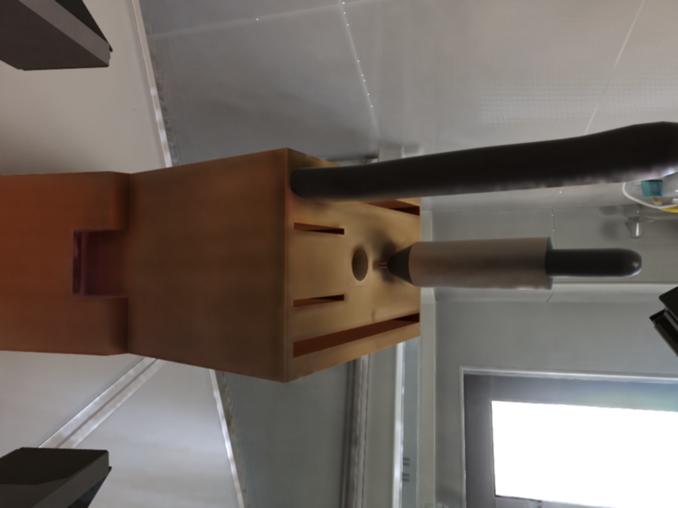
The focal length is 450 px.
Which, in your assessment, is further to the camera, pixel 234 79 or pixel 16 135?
pixel 234 79

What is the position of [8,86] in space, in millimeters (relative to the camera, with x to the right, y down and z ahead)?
(-180, -91, 249)

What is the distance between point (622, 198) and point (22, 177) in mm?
1318

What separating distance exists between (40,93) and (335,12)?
0.519m

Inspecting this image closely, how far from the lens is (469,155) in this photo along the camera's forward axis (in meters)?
0.111

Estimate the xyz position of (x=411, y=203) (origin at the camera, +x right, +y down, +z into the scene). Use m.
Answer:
(0.034, -0.024, 0.214)

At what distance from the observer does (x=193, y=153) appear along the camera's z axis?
1.100 m

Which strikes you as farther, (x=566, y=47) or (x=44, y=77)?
(x=566, y=47)

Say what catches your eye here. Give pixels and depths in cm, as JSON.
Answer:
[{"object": "knife", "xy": [550, 164], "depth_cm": 10.2}]

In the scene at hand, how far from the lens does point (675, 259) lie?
44.70 inches

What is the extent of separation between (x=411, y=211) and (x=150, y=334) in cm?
13.0

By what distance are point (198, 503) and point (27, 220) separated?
342 mm

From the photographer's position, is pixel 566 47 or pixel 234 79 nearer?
pixel 566 47

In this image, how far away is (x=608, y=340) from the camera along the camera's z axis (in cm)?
128.8

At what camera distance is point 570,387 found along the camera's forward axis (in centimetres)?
138.2

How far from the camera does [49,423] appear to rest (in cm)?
27.2

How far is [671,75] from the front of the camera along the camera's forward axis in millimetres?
754

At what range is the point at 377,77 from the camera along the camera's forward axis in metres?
0.806
